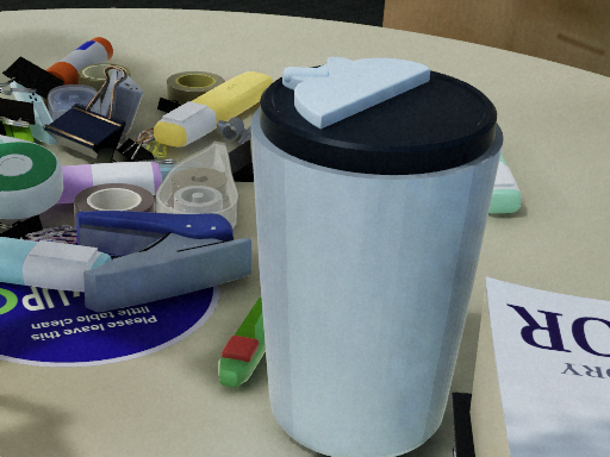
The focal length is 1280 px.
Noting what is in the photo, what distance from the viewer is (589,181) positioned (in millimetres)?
738

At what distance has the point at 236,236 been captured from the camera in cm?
65.8

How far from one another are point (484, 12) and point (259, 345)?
0.873 metres

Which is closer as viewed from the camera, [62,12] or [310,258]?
[310,258]

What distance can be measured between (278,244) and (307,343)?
0.128 feet

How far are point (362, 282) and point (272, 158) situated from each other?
2.10 inches

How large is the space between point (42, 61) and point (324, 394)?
0.483 m

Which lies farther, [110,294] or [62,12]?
[62,12]

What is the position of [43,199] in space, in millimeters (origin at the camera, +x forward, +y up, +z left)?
(641, 15, 132)

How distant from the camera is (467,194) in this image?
439mm

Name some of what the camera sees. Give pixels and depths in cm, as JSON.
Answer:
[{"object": "blue stapler", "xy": [144, 277], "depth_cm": 58.5}, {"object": "tumbler", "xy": [384, 262], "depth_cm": 43.9}, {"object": "glue stick", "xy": [94, 51], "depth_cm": 84.8}]

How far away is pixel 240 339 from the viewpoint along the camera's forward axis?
0.545 meters

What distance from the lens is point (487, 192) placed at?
0.452 metres

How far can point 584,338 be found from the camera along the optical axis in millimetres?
406

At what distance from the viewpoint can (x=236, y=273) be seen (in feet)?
2.006

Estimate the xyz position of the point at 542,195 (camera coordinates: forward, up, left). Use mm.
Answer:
(718, 18, -134)

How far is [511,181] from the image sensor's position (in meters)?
0.690

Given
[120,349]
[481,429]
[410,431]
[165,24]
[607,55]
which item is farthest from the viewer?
[607,55]
